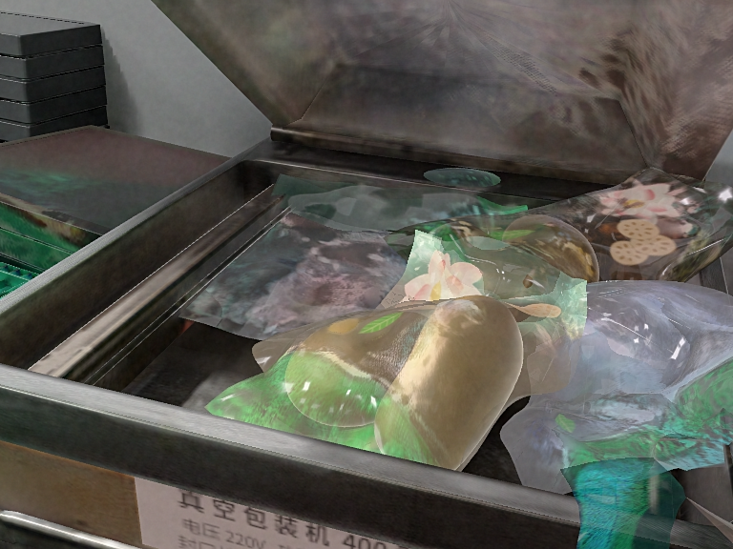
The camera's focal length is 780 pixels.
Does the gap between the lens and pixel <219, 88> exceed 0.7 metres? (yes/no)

Yes

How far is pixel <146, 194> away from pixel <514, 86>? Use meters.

0.50 metres

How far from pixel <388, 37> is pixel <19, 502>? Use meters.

0.48 metres

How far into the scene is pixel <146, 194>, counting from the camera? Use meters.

1.00 metres

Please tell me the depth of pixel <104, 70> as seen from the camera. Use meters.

1.40 metres

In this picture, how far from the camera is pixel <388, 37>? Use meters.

0.71 metres

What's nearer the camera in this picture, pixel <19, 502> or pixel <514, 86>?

Pixel <19, 502>

